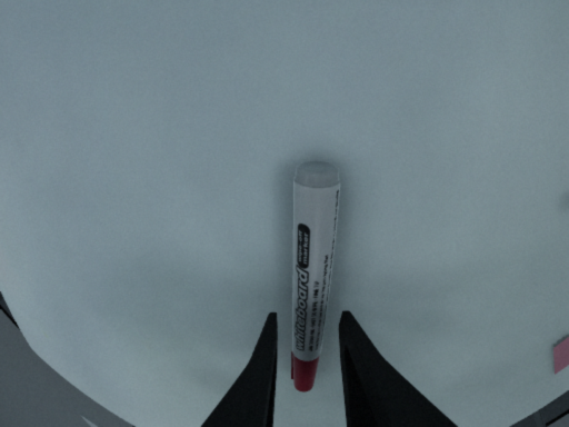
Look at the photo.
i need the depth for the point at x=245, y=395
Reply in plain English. Looking through the camera, the point at x=245, y=395 is about 6.7cm away.
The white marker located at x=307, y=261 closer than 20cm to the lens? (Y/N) Y
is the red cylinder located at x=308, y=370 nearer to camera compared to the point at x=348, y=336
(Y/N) N
